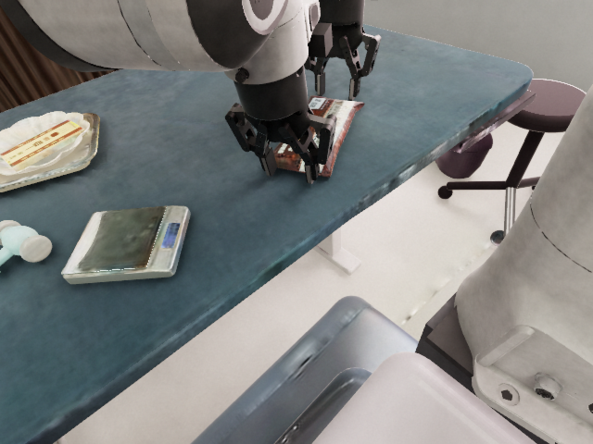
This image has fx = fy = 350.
The width of the digital scale is about 5.1 in.
